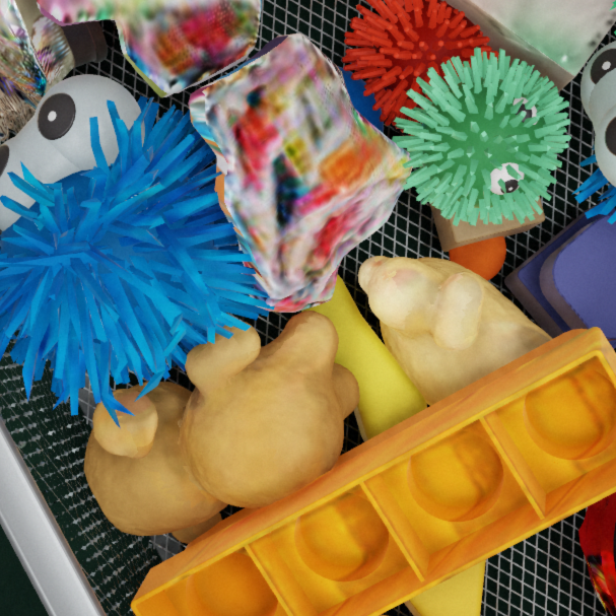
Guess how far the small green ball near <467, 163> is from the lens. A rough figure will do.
About 44 centimeters.

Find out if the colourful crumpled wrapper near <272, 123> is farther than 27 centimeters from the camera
Yes.

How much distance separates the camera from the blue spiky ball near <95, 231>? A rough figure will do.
About 42 centimeters.

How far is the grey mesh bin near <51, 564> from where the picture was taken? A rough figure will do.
About 41 centimeters.

